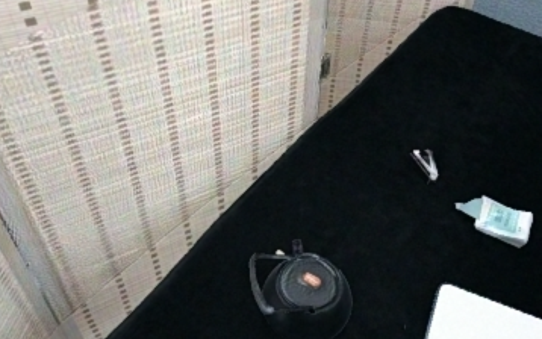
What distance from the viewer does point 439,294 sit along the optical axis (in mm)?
667

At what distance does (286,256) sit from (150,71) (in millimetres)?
287

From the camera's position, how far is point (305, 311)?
59.4 cm

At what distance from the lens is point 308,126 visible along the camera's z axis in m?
0.89

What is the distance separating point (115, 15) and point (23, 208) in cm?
29.6

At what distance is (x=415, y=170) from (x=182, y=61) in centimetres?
39.2

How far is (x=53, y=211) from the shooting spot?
2.453 feet

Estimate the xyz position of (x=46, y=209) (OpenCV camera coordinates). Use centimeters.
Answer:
(-30.5, 5.4, 73.9)

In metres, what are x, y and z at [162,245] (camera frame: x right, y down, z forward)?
(-0.183, 0.130, 0.919)

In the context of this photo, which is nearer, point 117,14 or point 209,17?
point 117,14

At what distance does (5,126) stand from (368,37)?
90.2cm

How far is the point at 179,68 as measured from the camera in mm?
689

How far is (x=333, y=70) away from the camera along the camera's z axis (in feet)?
4.51

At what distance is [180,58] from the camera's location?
0.68 m

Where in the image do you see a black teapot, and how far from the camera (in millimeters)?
(306,279), 611 millimeters

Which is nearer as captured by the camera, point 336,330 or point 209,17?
point 336,330

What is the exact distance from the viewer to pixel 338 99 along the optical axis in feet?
4.73
